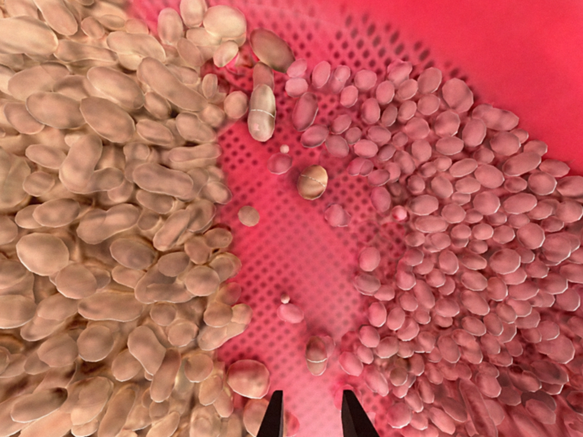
How far are you from pixel column 124, row 311? Measure from the fingertips. Spell it out.
Eighty-nine millimetres.
Before grasping pixel column 86, row 356, does the gripper need to go left?
Yes.
In the end effector frame, what up/down move lines me up with pixel column 86, row 356? Spell it out.
Five millimetres up.
Pixel column 86, row 356 is how far from the camera? Spell it out.
Ninety-nine millimetres.
